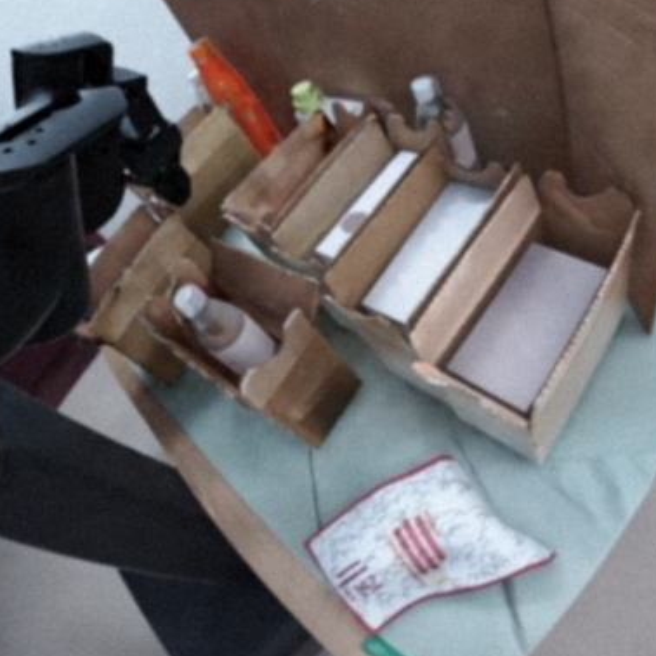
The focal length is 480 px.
is the clear water bottle at (238,334) further away than 70 centimetres from cam no
From where this photo was taken, how far away is the spot at (509,254), in cm? Round it. Spell it out. forty-five centimetres
How far away does the spot at (455,4) sit from the point where this was shot, in cm? Round it. Spell it out. forty-three centimetres
